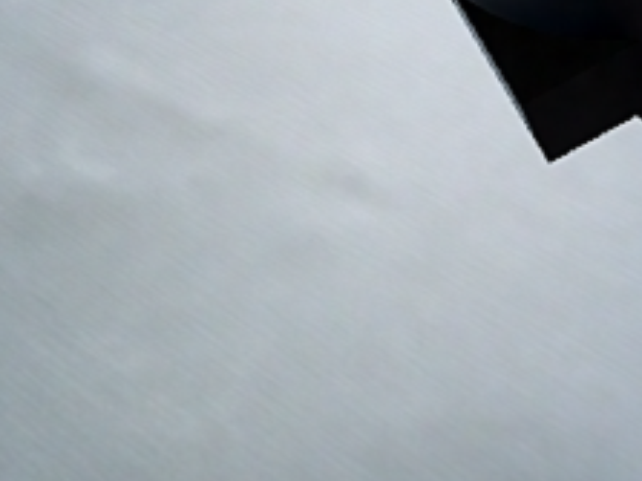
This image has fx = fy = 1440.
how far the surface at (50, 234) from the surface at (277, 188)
0.049 m.
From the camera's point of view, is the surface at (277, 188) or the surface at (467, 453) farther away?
The surface at (277, 188).
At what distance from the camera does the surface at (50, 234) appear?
0.301 m.
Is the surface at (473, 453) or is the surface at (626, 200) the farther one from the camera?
The surface at (626, 200).
